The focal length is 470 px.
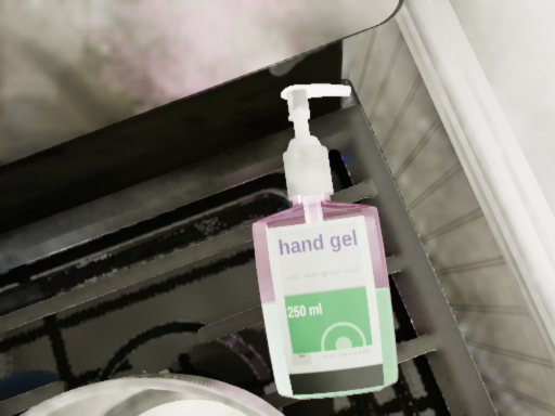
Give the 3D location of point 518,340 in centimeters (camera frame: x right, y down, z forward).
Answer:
(20.6, 11.3, 39.9)

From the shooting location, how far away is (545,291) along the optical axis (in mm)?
302

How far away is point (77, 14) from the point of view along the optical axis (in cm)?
17.2

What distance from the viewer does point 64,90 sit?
0.203 metres

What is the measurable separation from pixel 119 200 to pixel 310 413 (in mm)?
202

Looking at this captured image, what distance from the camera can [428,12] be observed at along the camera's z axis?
34.0cm

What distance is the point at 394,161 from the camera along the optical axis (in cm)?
57.1

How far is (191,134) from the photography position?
1.018ft

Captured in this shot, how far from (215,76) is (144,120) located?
2.81 inches

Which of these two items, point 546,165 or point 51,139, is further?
point 546,165

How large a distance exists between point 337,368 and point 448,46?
23.7 cm

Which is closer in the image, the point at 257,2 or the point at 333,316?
the point at 257,2

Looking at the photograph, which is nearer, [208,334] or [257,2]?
[257,2]

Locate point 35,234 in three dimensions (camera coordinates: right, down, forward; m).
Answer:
(-0.161, 0.018, 0.311)

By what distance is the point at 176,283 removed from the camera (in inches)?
14.20

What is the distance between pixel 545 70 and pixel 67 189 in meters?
0.303

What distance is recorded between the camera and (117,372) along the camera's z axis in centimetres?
34.6
